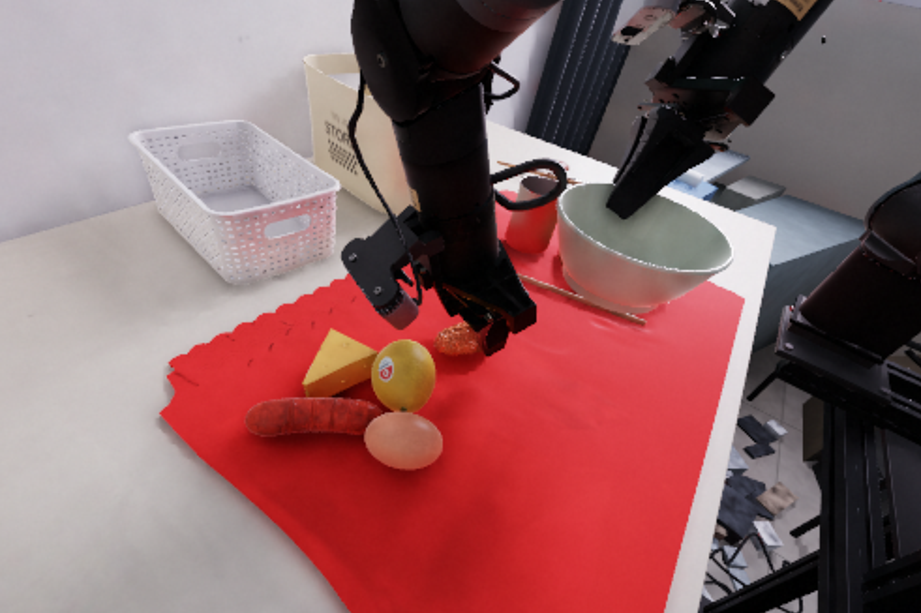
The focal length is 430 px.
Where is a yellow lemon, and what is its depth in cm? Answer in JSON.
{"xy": [406, 392], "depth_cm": 33.3}
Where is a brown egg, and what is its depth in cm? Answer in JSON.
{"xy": [415, 432], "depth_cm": 30.3}
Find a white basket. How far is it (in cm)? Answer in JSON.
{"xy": [231, 229], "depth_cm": 41.1}
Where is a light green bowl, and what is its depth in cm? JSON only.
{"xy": [655, 270], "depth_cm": 27.3}
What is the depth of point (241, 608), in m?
0.252
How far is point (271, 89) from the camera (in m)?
0.606
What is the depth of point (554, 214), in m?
0.549
